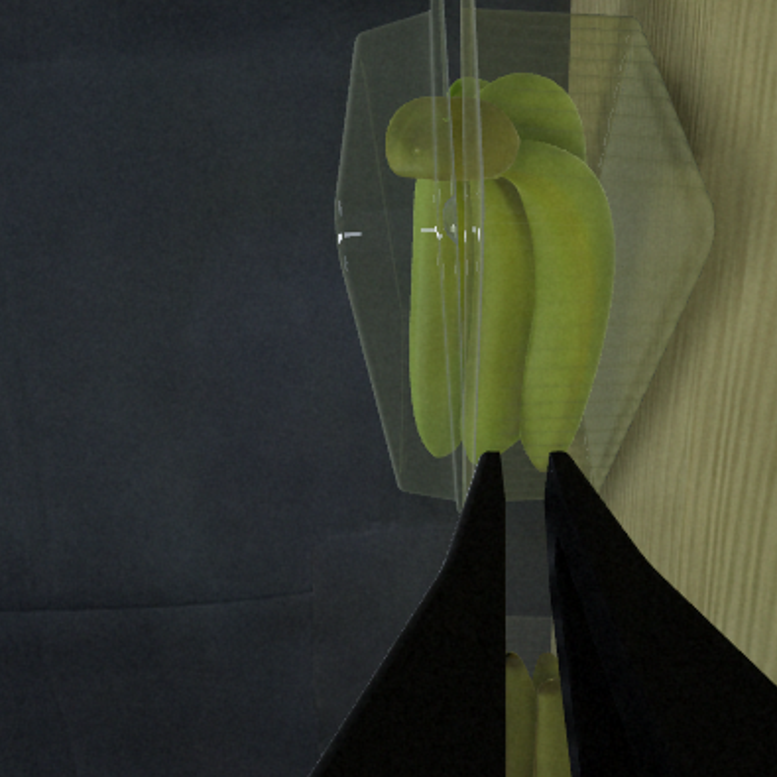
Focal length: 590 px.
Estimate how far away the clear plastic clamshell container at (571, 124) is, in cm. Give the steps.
Actual size ≈ 9.9 cm
Edges: (342, 268), (701, 178)
Apparent size = sqrt((701 - 342)^2 + (268 - 178)^2) = 370 px
Depth = focal length * actual size / apparent size = 590 * 9.9 / 370 = 15.8 cm
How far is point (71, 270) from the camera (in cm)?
41.0
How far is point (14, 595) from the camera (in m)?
0.467
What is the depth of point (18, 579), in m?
0.466
